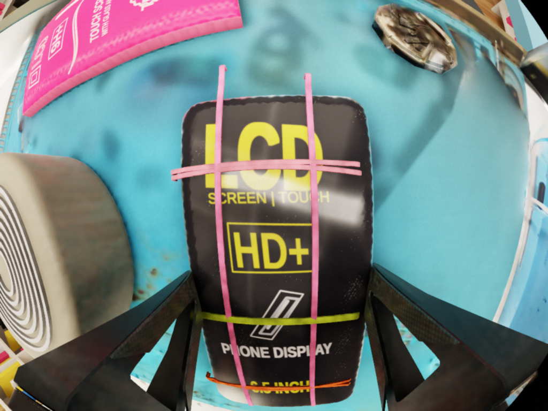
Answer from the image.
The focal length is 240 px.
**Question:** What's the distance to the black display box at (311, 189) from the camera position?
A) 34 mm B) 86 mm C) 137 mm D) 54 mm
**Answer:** B

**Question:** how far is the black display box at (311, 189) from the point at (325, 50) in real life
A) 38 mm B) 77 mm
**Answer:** B

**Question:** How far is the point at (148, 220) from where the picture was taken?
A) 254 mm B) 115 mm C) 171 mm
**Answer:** B

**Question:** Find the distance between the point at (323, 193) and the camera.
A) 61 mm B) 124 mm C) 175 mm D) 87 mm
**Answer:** D

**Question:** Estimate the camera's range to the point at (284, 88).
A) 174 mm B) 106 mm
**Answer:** B

